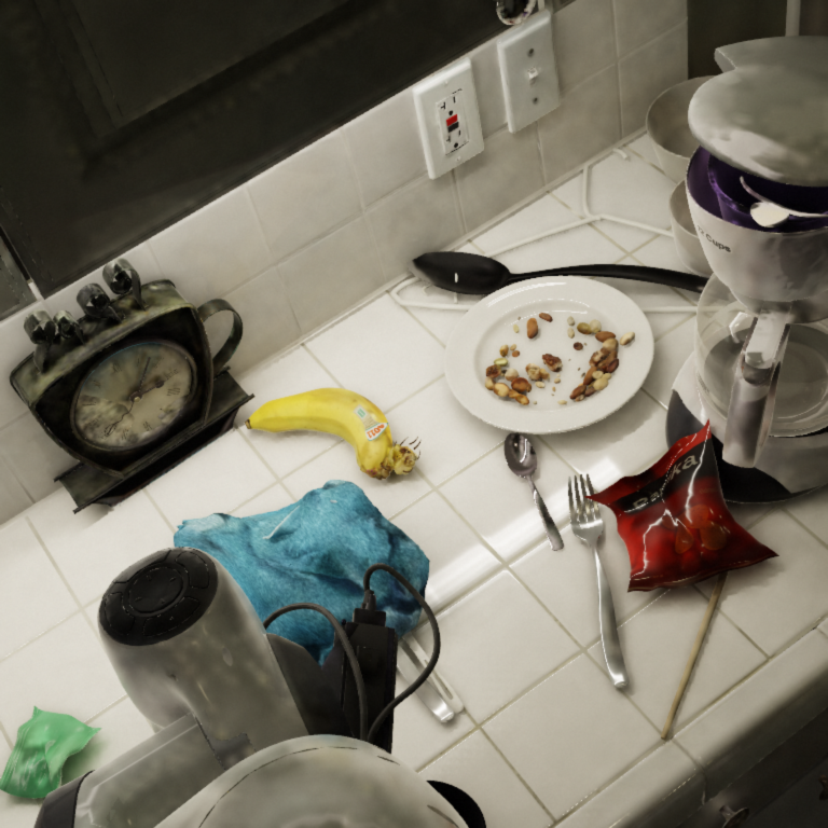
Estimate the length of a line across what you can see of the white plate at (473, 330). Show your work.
Real size ≈ 20.7 cm
Edges: (444, 355), (653, 355)
Size in the image = 653 - 444 = 209 px
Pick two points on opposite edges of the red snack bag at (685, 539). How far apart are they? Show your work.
Real size ≈ 11.3 cm
Edges: (649, 468), (706, 579)
Size in the image = sqrt((706 - 649)^2 + (579 - 468)^2) = 125 px
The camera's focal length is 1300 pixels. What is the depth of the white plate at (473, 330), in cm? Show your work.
Distance from the camera = focal length * real size / size in the image = 1300 * 20.7 / 209 = 128.8 cm
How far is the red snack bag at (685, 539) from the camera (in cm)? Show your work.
Distance from the camera = focal length * real size / size in the image = 1300 * 11.3 / 125 = 117.5 cm
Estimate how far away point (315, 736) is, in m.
0.50
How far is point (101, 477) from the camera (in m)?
1.29
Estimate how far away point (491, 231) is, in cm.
144.5
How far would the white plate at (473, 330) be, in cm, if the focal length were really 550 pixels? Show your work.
Distance from the camera = focal length * real size / size in the image = 550 * 20.7 / 209 = 54.5 cm
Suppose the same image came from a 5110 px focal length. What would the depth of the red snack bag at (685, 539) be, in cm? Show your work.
Distance from the camera = focal length * real size / size in the image = 5110 * 11.3 / 125 = 461.9 cm
